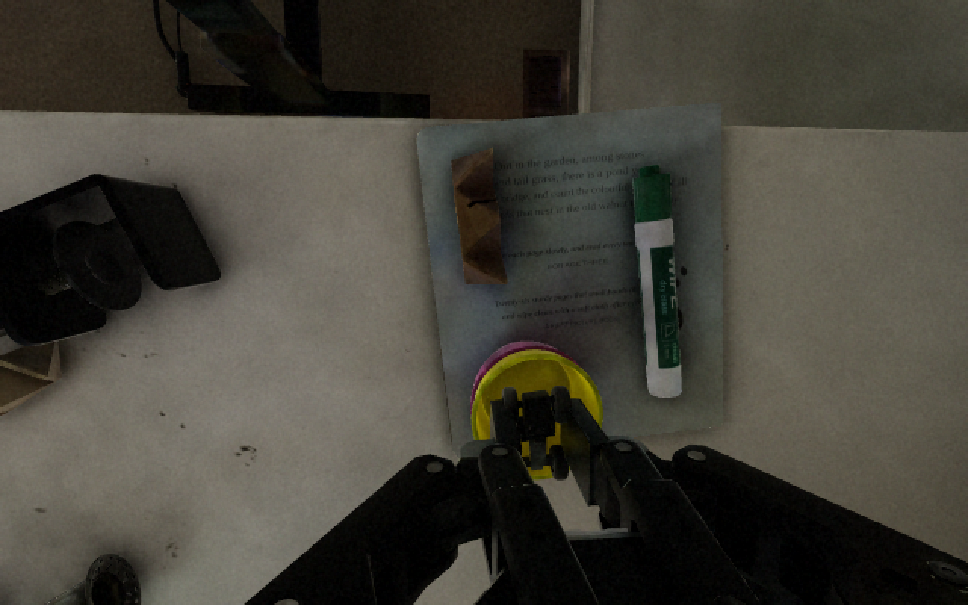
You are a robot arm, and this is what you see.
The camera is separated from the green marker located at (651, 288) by 218 millimetres.
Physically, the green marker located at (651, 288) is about 93 millimetres in length.
